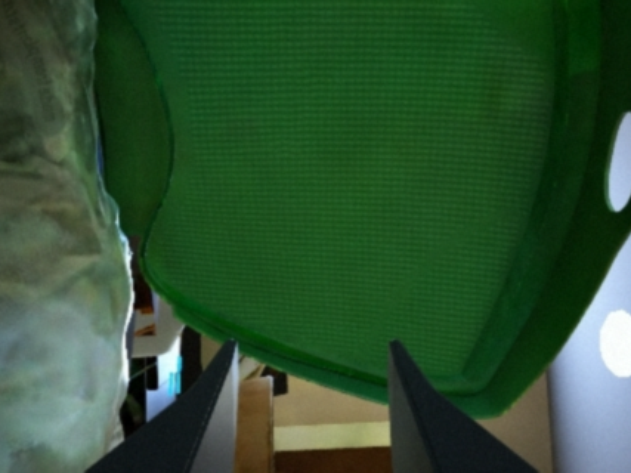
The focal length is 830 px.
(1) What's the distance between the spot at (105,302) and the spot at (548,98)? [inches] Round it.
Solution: 8 inches
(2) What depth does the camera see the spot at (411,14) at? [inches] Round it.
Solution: 13 inches
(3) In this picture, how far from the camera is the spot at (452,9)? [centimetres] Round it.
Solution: 32 centimetres
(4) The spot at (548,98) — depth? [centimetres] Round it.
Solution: 33 centimetres
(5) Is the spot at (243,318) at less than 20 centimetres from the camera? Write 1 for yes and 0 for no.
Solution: 0
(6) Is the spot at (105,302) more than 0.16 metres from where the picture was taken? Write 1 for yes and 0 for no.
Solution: 1
